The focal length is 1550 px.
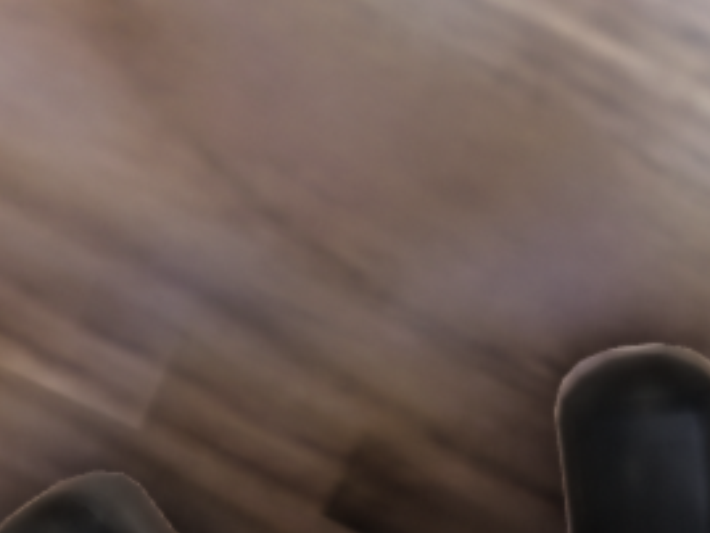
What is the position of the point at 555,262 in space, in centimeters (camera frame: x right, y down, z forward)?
(2.5, -0.1, 19.5)

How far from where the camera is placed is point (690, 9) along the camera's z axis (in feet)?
0.612

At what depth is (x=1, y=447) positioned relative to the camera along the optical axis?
211 millimetres

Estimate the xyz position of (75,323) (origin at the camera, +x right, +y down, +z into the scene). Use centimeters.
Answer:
(-3.5, 0.7, 20.6)

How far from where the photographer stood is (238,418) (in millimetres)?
205

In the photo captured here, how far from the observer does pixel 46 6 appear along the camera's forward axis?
199 millimetres

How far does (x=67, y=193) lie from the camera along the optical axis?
0.203 metres

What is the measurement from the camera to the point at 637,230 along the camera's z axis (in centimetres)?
19.2

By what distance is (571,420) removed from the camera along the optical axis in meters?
0.170

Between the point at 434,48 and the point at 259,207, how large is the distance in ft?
0.097

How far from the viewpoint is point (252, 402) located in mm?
204

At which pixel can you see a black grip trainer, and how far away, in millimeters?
[647,484], 168 millimeters
